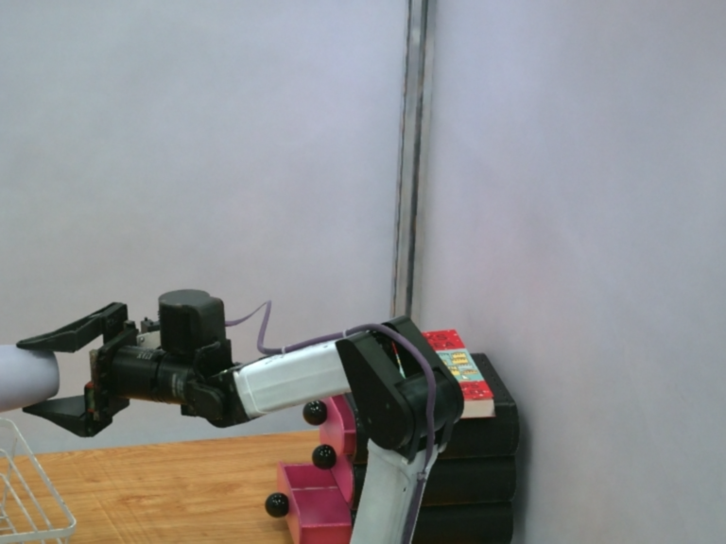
**Question:** Less than 10 metres from the camera: is that where the point at (203, 15) is? (yes/no)
**Answer:** yes

**Question:** Less than 7 metres from the camera: is that where the point at (375, 380) is? (yes/no)
**Answer:** yes

**Question:** Less than 2 metres from the camera: is that where the point at (201, 373) is? (yes/no)
**Answer:** no

**Question:** Less than 9 metres from the camera: is that where the point at (24, 366) is? (yes/no)
**Answer:** yes

